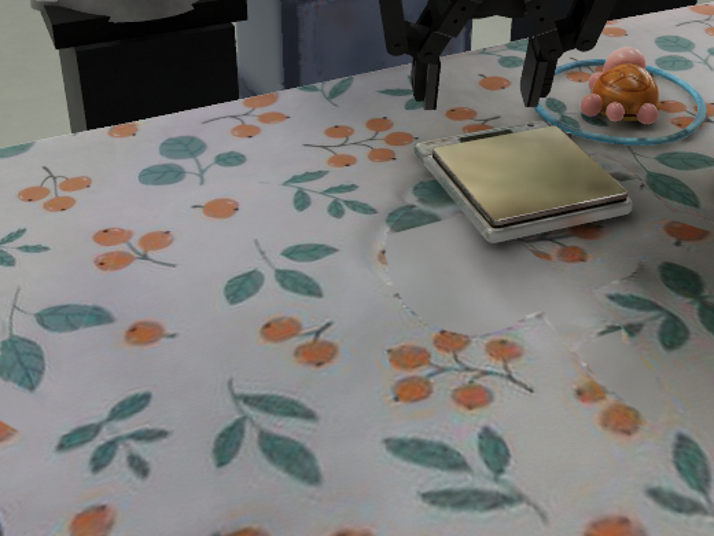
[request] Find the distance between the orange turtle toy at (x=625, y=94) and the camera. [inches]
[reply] Approx. 33.1 in.
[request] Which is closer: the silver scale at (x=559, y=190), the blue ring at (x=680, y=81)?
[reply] The silver scale.
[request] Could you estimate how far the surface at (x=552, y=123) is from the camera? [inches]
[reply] Approx. 33.2 in.
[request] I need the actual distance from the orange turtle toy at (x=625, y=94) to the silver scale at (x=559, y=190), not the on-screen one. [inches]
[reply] Approx. 5.7 in.
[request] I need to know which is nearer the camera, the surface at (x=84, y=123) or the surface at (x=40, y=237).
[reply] The surface at (x=40, y=237).
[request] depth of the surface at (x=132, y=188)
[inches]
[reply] Approx. 30.5 in.
